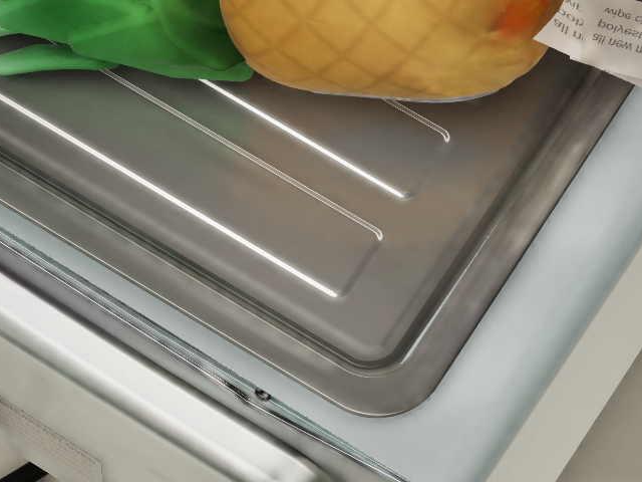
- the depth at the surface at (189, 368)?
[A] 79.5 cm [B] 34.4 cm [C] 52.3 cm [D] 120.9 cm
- [A]
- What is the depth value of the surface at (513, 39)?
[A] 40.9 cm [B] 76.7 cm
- [B]
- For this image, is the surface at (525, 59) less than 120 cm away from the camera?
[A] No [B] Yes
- [B]
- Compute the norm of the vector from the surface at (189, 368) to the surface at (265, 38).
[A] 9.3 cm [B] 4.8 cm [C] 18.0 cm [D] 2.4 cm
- [A]
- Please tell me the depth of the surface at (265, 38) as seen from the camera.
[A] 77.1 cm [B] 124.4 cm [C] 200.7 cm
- [A]
